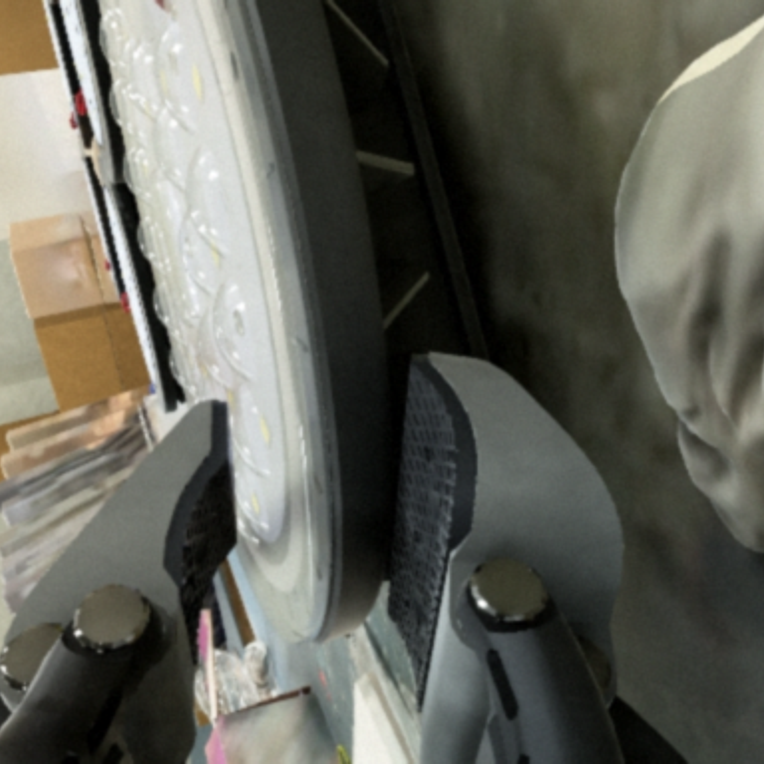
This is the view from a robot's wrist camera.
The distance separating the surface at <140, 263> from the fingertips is 38.0cm.
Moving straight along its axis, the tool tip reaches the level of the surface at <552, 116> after 1.8cm.
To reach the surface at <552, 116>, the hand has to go right.
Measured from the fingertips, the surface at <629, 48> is 7.3cm away.
